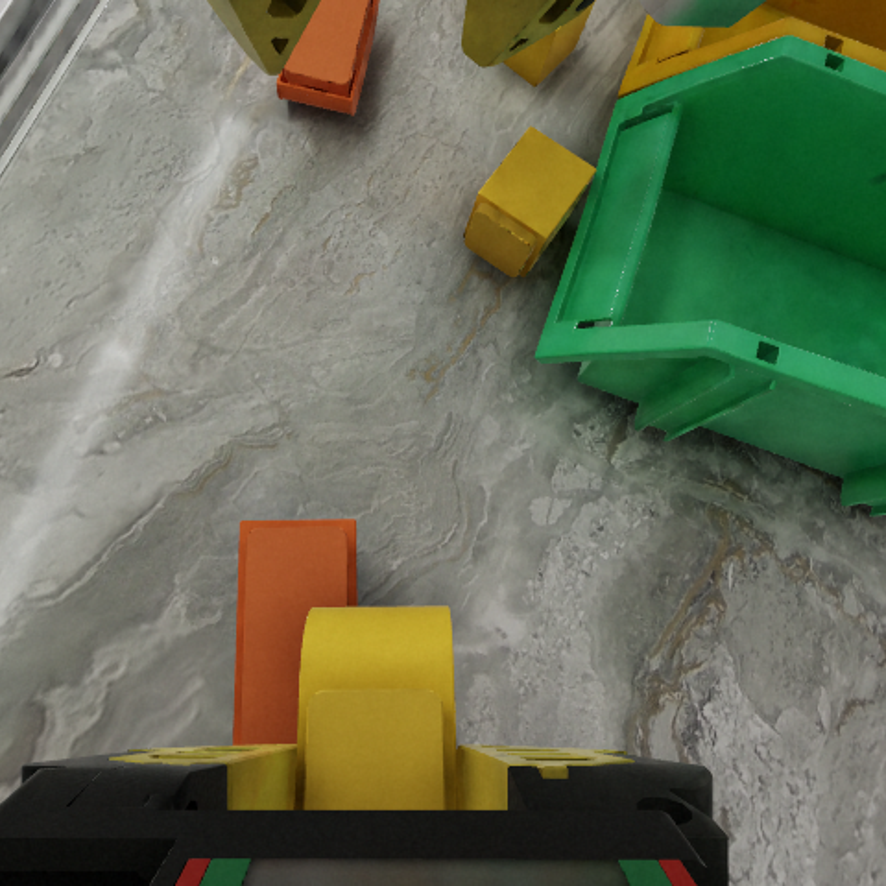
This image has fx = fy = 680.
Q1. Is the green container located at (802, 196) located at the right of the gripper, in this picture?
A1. Yes.

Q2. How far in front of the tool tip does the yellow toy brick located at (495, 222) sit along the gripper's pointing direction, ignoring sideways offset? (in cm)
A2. Roughly 11.3 centimetres.

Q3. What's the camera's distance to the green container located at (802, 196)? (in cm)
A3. Roughly 28.0 centimetres.

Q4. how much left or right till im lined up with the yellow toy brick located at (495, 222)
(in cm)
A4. Right 4.0 centimetres.

